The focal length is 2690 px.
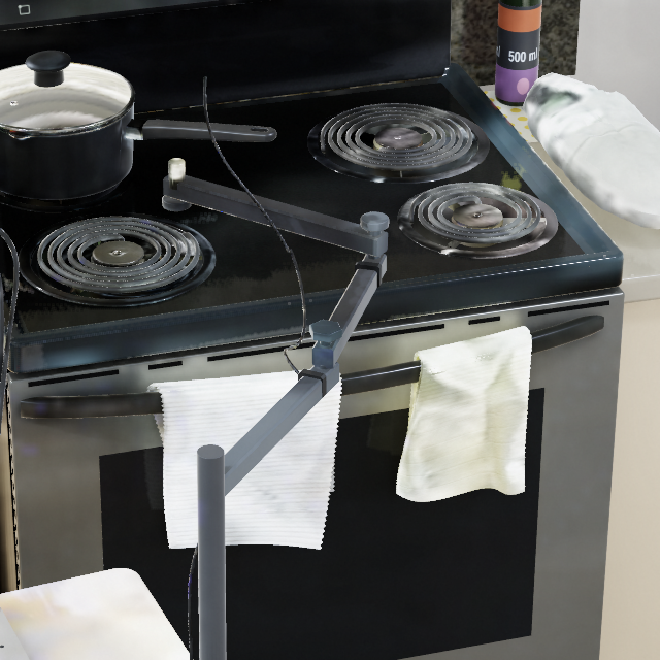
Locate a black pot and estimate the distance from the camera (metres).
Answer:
(103, 146), 3.261 metres

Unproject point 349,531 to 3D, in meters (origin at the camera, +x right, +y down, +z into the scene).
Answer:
(0.023, 0.243, 3.232)

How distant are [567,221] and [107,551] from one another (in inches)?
27.00

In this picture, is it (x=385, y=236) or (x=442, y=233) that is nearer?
(x=385, y=236)

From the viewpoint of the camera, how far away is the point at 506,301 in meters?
3.15

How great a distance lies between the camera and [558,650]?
11.220 ft

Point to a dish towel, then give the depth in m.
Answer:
(483, 420), 3.161 m

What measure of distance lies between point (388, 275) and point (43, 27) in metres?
0.62

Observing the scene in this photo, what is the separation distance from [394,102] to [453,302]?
1.701 feet

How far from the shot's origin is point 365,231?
283.7 centimetres

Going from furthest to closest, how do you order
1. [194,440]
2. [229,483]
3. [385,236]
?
[194,440] > [385,236] > [229,483]

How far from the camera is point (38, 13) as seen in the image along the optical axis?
339.9 cm

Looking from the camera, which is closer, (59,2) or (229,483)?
(229,483)

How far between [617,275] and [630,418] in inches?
10.85

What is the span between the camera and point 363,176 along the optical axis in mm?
3362

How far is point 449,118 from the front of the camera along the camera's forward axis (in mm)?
3506

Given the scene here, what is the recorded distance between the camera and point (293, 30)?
139.62 inches

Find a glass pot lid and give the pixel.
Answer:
[25,104]

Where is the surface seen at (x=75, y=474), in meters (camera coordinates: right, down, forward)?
(-0.291, 0.166, 3.078)

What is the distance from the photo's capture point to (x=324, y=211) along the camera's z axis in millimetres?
3281
